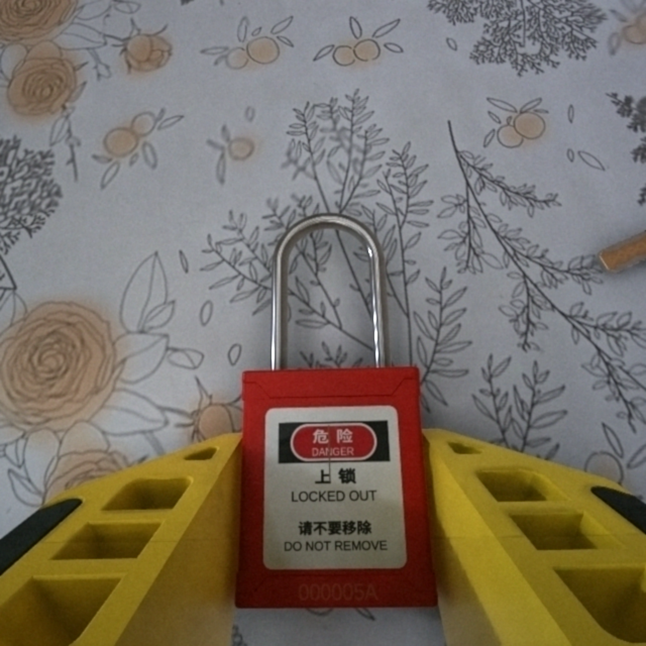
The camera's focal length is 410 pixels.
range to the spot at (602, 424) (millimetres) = 108
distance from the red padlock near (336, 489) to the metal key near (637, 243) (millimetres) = 109
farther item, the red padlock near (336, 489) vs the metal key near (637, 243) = metal key
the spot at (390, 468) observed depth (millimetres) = 82
